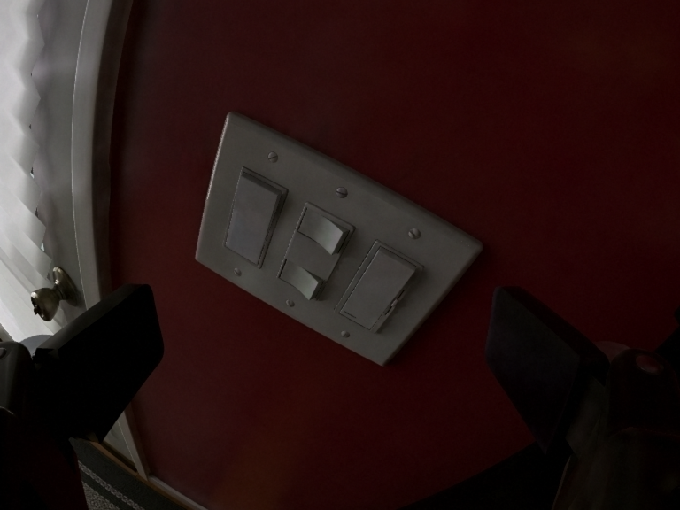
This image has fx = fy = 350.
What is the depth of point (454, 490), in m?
0.259
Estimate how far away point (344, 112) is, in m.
0.178
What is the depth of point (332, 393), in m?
0.301
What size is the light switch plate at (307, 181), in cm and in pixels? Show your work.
Real size ≈ 16.7 cm
Edge pixels: (210, 180), (437, 306)
Apparent size = √((437 - 210)² + (306 - 180)²) = 260 px
